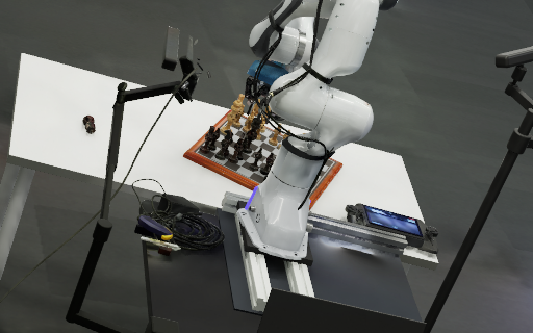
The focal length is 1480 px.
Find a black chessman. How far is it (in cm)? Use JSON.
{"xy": [238, 147], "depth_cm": 403.4}
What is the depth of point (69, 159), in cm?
380.2
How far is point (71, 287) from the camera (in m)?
4.629
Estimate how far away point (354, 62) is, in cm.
346.2
